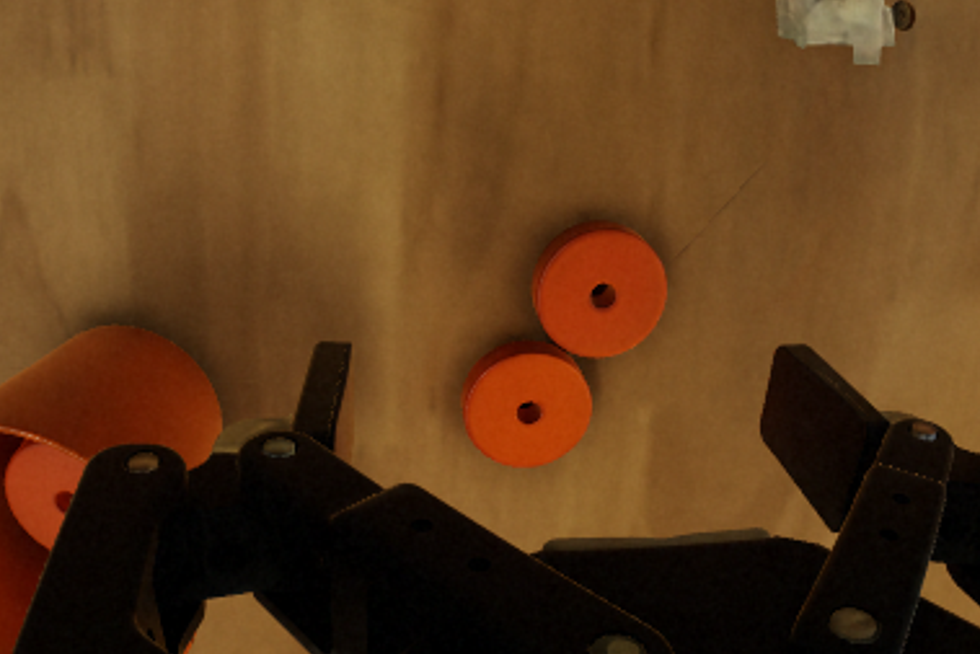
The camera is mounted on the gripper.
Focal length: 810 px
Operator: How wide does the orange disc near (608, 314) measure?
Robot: 36 millimetres
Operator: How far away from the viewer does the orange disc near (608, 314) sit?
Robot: About 214 millimetres from the camera.
